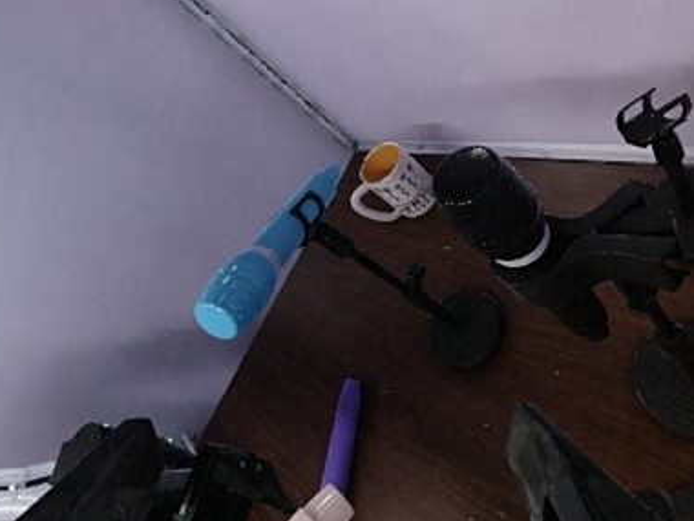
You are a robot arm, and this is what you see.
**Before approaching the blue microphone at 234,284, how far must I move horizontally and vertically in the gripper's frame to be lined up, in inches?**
3.0 in left, 4.6 in down

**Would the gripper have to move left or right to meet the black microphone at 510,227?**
right

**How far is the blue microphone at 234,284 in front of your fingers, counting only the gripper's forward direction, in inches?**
about 7.9 in

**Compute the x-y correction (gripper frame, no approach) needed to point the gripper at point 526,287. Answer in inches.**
4.3 in right, 3.1 in down

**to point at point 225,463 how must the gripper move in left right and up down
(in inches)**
4.2 in left, 12.2 in down

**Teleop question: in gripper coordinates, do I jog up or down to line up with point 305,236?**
down

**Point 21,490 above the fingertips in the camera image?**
no

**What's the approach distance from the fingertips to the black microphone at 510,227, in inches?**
about 4.9 in

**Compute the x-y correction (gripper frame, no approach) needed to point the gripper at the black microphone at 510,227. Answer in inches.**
3.3 in right, 1.0 in down

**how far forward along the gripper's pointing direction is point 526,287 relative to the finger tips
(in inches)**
about 5.7 in

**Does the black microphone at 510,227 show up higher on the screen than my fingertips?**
yes

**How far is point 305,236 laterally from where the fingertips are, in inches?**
1.3 in left

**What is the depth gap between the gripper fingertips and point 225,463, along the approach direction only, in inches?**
about 7.5 in

